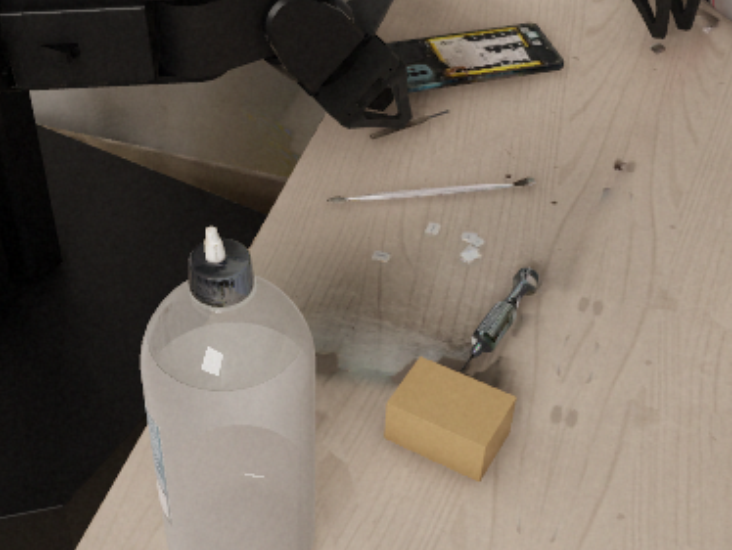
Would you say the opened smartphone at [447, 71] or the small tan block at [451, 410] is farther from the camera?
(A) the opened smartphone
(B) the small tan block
A
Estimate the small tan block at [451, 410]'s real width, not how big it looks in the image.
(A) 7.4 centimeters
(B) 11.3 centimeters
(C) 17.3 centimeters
A
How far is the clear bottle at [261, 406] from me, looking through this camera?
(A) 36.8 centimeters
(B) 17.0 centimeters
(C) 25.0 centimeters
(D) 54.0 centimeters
D
